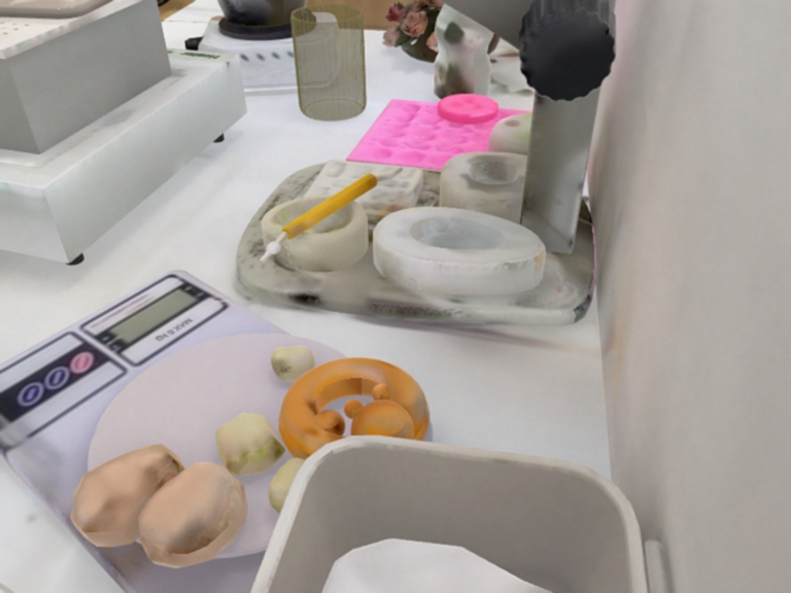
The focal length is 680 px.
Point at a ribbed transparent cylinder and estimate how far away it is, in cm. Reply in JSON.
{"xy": [334, 73], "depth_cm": 59.5}
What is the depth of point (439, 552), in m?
0.229
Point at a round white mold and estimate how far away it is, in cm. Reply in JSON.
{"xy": [484, 253], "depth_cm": 38.2}
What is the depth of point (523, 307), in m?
0.385
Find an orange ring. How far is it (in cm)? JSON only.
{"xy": [301, 400], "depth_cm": 28.5}
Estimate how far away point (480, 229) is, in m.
0.410
